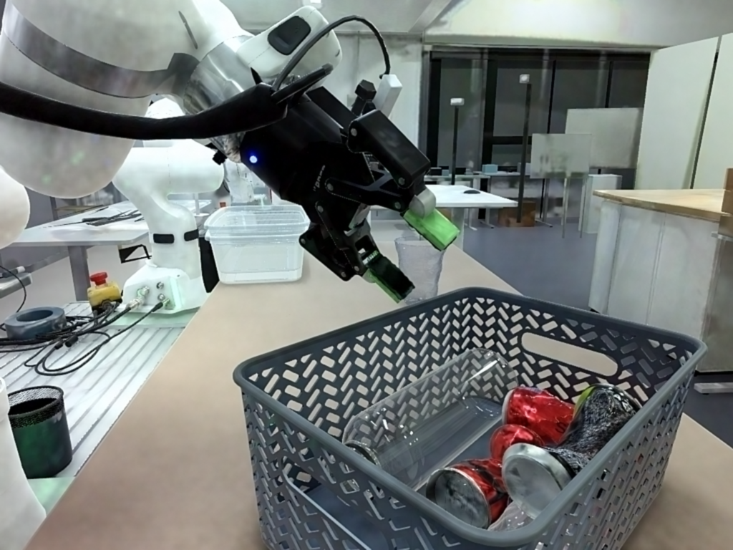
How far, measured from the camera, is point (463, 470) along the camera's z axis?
350 mm

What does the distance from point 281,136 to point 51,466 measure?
22.36 inches

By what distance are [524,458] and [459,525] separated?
0.109 meters

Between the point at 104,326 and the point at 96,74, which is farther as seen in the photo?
the point at 104,326

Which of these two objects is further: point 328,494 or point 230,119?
point 328,494

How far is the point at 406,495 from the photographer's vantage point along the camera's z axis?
0.217 metres

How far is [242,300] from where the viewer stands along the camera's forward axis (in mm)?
917

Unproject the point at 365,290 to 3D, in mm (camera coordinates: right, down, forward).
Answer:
(-2, 31, 979)

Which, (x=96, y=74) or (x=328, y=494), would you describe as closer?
(x=96, y=74)

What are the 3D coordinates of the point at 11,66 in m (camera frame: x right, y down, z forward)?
(-0.226, -0.133, 0.314)

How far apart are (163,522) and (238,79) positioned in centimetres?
33.8

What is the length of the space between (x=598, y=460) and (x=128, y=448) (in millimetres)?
416

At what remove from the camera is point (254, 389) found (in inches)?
12.18

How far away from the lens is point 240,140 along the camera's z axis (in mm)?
383

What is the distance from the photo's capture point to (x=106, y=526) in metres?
0.373

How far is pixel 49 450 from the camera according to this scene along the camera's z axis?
636 mm

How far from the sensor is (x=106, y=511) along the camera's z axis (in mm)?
389

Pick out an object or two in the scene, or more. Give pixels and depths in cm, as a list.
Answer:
- emergency stop button (108,293): 122.3 cm
- pen cup (46,446): 63.3 cm
- blue-grey basket (300,529): 30.7 cm
- clear plastic container (241,258): 99.2 cm
